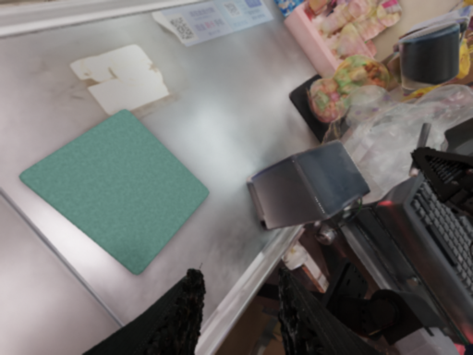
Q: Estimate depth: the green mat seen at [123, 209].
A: 313 mm.
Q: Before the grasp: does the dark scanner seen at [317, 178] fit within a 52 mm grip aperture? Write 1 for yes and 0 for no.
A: 0
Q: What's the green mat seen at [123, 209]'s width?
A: 182 mm.
